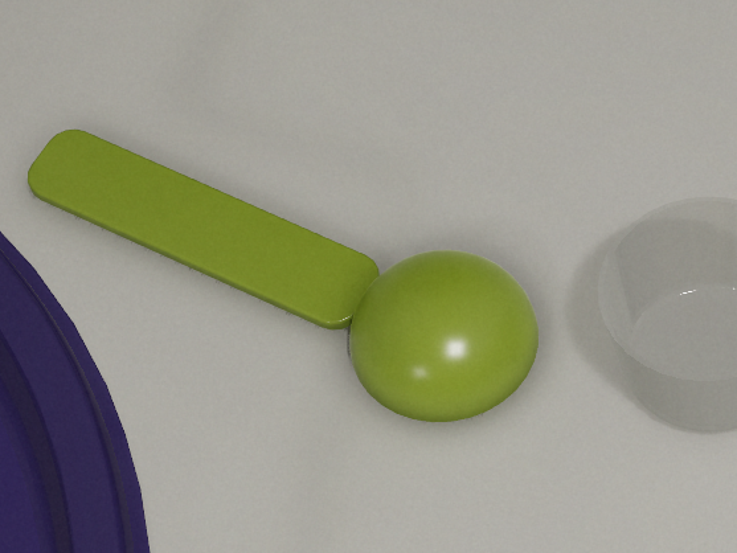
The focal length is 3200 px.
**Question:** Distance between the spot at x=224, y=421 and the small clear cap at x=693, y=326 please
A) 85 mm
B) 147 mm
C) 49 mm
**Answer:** A)

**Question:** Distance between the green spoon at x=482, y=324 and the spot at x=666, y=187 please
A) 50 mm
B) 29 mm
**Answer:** A)

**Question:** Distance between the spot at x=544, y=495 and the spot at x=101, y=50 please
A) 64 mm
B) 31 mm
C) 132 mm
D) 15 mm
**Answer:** C)

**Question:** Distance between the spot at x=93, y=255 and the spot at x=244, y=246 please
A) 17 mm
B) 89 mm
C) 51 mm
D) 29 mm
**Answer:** D)

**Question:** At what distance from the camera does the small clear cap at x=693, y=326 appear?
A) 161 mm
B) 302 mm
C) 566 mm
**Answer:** C)

